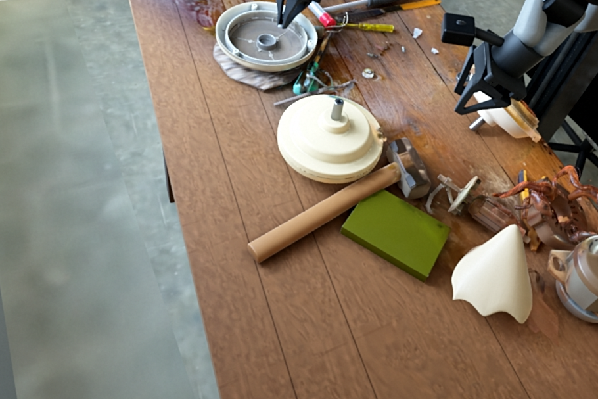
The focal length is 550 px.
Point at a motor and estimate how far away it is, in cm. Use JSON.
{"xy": [585, 272], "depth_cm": 79.7}
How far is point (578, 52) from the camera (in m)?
1.341
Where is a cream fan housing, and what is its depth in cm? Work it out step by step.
Location: (328, 151)
Opposite edges: (280, 119), (379, 158)
Apparent size = sqrt((379 - 280)^2 + (158 - 119)^2) = 106 px
Real size: about 17.9 cm
Distance = focal length * real size / apparent size = 550 * 17.9 / 106 = 92.9 cm
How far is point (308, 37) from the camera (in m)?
1.117
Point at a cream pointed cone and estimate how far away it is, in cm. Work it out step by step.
Location: (505, 259)
Opposite edges: (452, 284), (528, 272)
Apparent size = sqrt((528 - 452)^2 + (284 - 272)^2) = 77 px
Real size: about 11.3 cm
Distance = focal length * real size / apparent size = 550 * 11.3 / 77 = 80.7 cm
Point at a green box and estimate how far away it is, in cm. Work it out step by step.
Location: (380, 225)
Opposite edges: (355, 207), (438, 255)
Apparent size = sqrt((438 - 355)^2 + (255 - 207)^2) = 96 px
Real size: about 15.0 cm
Distance = focal length * real size / apparent size = 550 * 15.0 / 96 = 85.9 cm
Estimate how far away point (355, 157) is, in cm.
89.5
